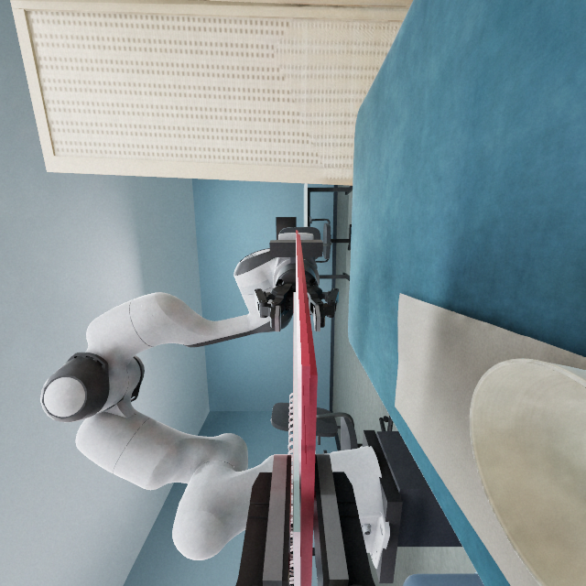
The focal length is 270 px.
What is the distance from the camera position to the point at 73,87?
83.3cm

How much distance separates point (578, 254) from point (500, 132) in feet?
0.443

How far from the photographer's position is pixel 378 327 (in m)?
0.595

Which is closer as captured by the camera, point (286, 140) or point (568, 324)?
point (568, 324)

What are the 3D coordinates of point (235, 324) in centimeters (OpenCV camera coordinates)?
(-12.8, 7.1, 60.3)

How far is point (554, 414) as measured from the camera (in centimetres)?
17.5

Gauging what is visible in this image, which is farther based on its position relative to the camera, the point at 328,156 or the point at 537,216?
the point at 328,156

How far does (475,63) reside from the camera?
0.895ft

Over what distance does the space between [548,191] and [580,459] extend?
178mm

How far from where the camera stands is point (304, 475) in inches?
3.34

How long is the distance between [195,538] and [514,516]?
484mm

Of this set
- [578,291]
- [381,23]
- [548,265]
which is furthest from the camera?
[381,23]

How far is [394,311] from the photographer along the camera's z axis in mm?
501

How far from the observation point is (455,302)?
0.310 metres

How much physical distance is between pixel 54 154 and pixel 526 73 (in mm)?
1197

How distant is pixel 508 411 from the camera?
0.614 ft

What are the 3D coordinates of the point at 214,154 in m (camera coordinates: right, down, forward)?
(-0.256, -0.454, 0.884)
